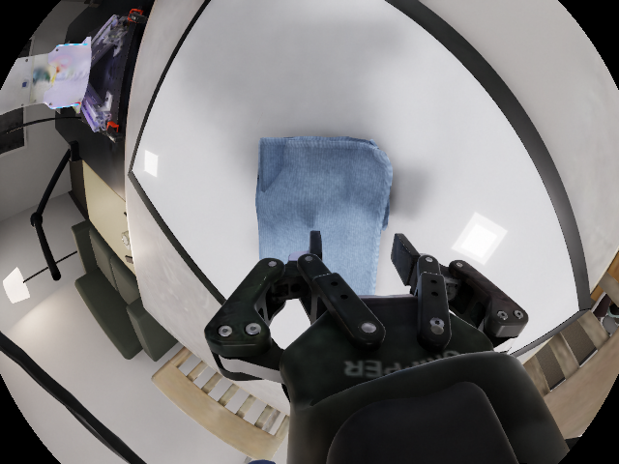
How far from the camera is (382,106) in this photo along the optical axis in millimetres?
161

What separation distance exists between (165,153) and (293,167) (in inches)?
8.40

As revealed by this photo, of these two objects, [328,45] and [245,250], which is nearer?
[328,45]

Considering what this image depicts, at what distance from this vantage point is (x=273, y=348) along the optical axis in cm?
7.7

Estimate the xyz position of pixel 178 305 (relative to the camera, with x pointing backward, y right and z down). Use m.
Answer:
(-0.442, -0.288, 0.162)

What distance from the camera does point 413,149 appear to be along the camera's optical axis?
164mm

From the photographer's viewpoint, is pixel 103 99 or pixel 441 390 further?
pixel 103 99

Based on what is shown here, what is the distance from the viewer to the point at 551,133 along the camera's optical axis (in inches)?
4.47

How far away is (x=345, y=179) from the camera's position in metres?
0.18

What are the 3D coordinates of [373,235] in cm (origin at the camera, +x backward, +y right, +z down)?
(-19.0, 5.4, 0.3)

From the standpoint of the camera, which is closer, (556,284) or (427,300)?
(427,300)

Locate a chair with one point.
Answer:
(259, 439)

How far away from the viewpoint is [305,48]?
0.16 m

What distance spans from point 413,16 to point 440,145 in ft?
0.37

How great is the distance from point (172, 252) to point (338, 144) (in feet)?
1.14

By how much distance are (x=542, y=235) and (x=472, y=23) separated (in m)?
0.20

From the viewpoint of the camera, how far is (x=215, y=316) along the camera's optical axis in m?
0.08

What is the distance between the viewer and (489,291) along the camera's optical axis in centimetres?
8.9
